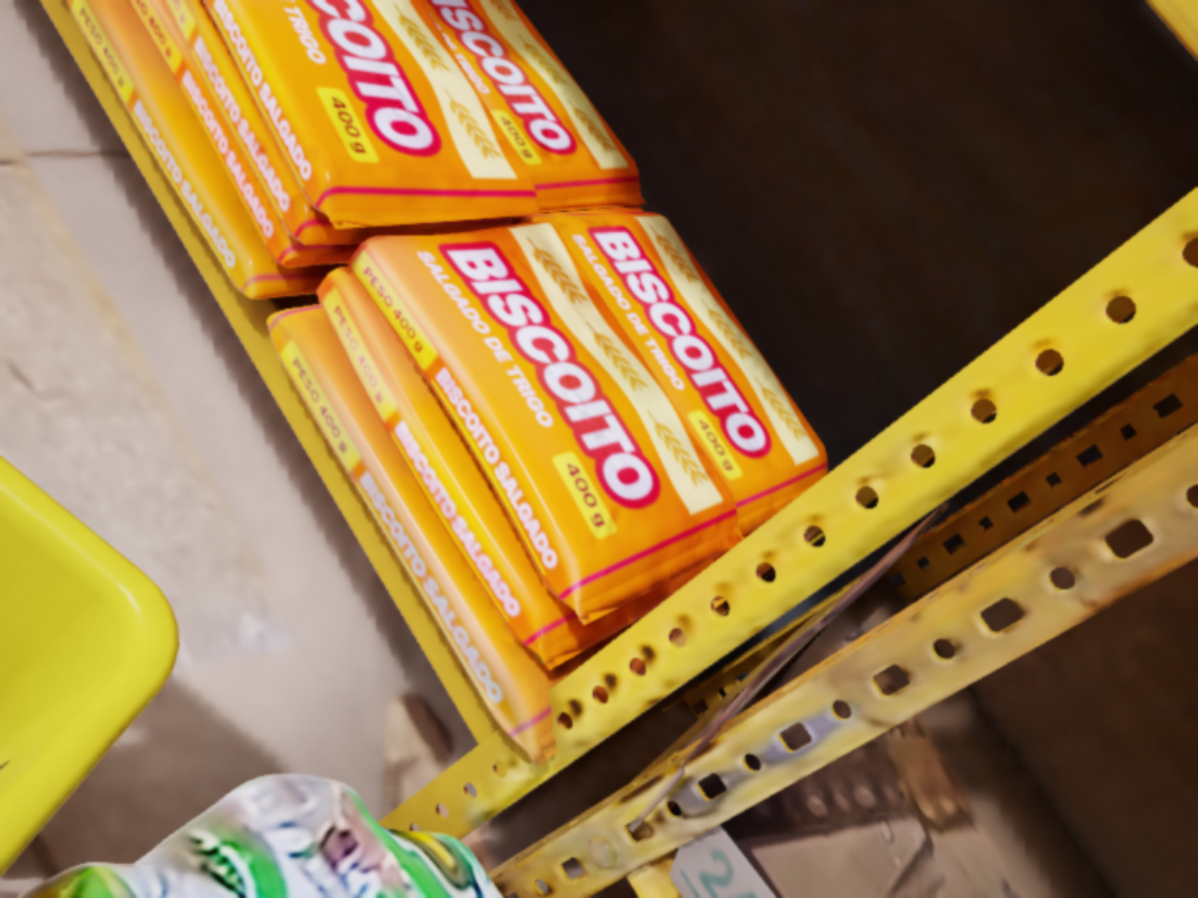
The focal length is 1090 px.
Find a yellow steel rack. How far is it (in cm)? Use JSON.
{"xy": [1105, 580], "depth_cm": 35.0}
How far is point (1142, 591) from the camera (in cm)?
63.9
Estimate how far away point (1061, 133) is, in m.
0.64
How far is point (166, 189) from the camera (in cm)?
56.2
